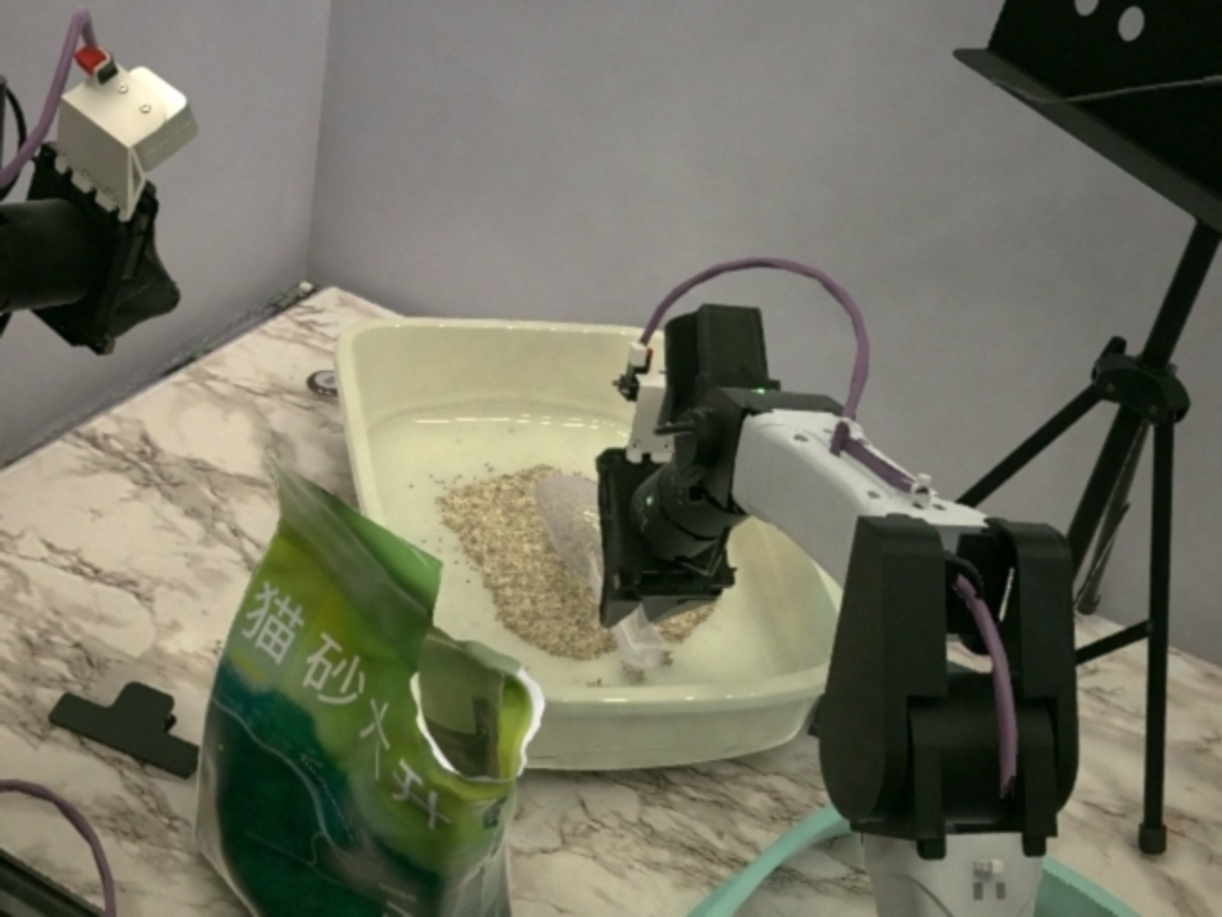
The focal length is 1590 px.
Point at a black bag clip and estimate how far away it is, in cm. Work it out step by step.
Position in the image: (144, 711)
Edge pixels: (118, 752), (147, 685)
Span in the image = sqrt((147 - 118)^2 + (752 - 685)^2) = 73 px
Actual span: about 4.7 cm
Depth = focal length * actual span / span in the image = 1590 * 4.7 / 73 = 102.4 cm
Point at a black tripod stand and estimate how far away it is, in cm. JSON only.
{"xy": [1161, 92], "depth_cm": 97.1}
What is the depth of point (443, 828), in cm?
77.5
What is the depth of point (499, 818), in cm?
80.4
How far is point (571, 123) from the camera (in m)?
1.38
